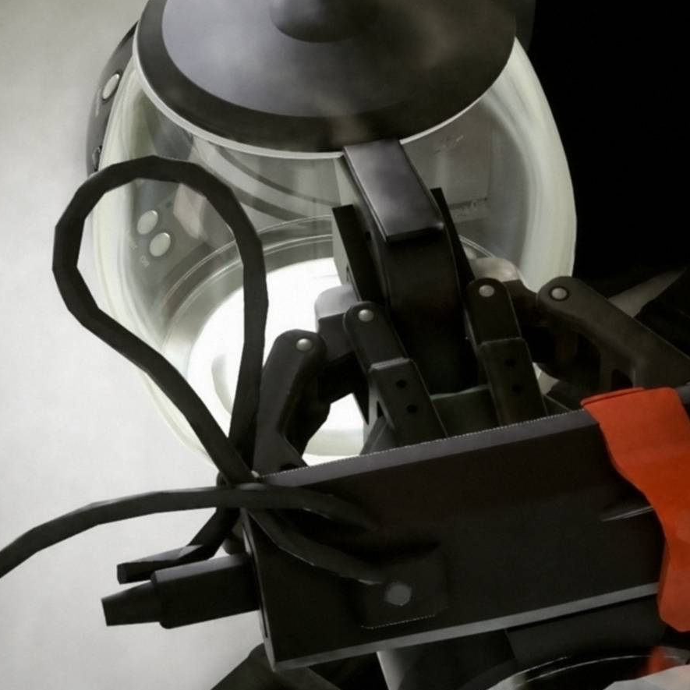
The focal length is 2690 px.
Q1. what depth is the spot at (69, 301) at
Round it. Write numbers in words.
A1. fifty-six centimetres

Q2. Which is nearest the camera out of the spot at (483, 326) and the spot at (483, 473)?
A2. the spot at (483, 473)

Q3. depth from camera for the spot at (75, 660)
Round it. Write numbers in words.
A3. eighty-eight centimetres

